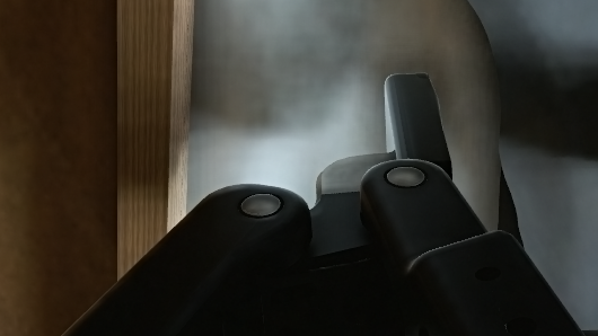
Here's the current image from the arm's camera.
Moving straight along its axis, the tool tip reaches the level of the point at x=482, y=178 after 0.3 inches.
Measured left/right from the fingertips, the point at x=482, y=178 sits 0.3 inches to the left.
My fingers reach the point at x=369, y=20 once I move 1.1 inches to the left, 0.5 inches up and 0.5 inches forward.
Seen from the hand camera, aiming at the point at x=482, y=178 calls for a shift down.
